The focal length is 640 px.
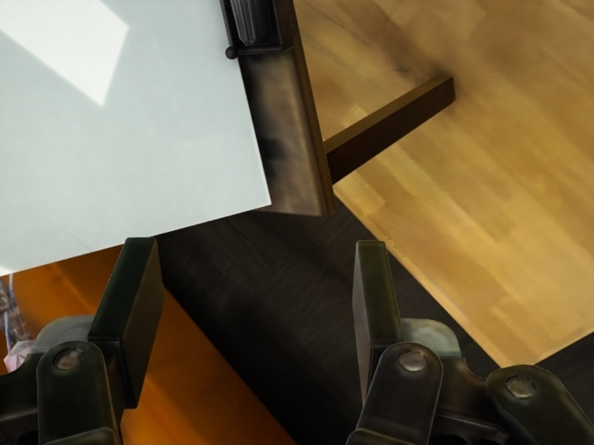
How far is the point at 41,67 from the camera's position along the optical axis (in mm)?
320

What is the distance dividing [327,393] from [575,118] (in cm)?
164.4

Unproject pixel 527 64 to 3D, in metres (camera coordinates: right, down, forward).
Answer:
(0.165, -0.113, 0.455)

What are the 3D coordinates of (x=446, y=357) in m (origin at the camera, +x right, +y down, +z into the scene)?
(0.031, 0.028, 0.130)

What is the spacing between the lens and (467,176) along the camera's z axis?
0.523m

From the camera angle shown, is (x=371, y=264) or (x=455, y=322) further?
(x=455, y=322)

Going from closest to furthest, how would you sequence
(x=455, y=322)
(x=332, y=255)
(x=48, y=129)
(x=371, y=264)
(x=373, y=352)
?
(x=373, y=352)
(x=371, y=264)
(x=48, y=129)
(x=455, y=322)
(x=332, y=255)

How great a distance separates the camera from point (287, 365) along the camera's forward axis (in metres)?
2.043

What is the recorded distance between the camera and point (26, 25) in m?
0.313

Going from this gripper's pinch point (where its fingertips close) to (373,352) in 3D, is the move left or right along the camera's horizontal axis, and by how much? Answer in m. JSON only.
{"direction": "right", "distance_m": 0.026}

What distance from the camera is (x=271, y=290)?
1929 mm

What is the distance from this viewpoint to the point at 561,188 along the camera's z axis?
1.571ft

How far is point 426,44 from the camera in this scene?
19.52 inches

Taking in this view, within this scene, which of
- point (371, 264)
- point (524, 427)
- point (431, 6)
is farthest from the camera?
point (431, 6)

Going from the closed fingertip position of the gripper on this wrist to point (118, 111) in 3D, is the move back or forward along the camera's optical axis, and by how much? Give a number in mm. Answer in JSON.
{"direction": "forward", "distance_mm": 168}

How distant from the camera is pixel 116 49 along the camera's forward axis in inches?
12.79

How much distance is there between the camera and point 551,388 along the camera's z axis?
115 mm

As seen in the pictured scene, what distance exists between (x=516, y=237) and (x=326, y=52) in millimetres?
225

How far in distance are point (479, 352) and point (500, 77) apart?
1.178 meters

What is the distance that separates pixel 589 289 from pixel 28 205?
0.410m

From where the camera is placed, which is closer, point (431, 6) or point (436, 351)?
point (436, 351)

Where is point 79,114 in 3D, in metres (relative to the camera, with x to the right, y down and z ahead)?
(-0.113, -0.056, 0.332)

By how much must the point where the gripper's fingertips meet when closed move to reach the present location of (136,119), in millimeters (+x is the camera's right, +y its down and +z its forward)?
(-75, -65, 171)

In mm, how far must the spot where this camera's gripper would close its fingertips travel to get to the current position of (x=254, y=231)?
1693

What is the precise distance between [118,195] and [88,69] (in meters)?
0.069

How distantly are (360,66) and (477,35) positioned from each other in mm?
107

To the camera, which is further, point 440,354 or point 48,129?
point 48,129
